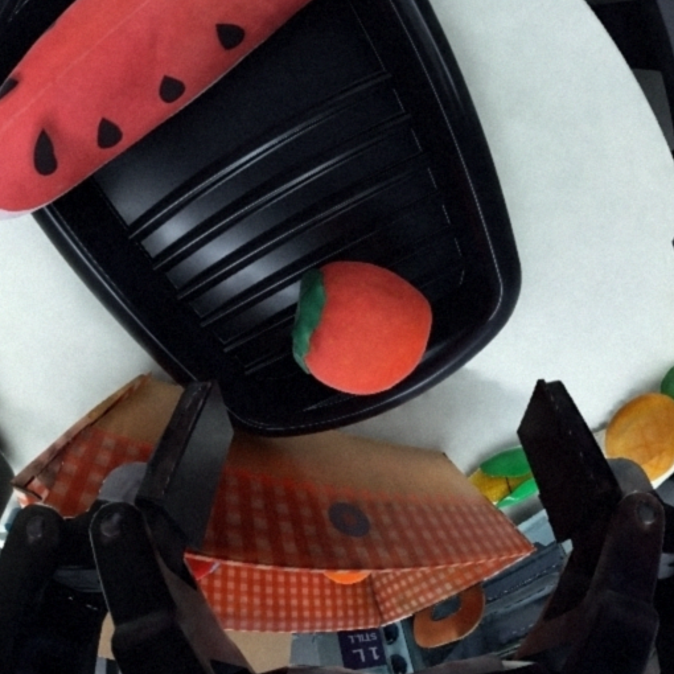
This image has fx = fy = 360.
what is distance of the orange toy pineapple @ <662, 422> to the camera
[A] 14.4 cm
[B] 22.9 cm
B
Depth-wise, which is further back, the surface at <250, 584> or the small red fruit @ <340, 342>?
[A] the small red fruit @ <340, 342>
[B] the surface at <250, 584>
B
Nearer to camera: the surface at <214, 66>, or the surface at <406, 278>?
[A] the surface at <214, 66>
[B] the surface at <406, 278>
A
20 cm — is the surface at <227, 465> closer than that to the camera?
[A] Yes
[B] No
A
Identify the one closer to the camera: the surface at <298, 290> or the surface at <489, 572>.
[A] the surface at <298, 290>
[B] the surface at <489, 572>
A
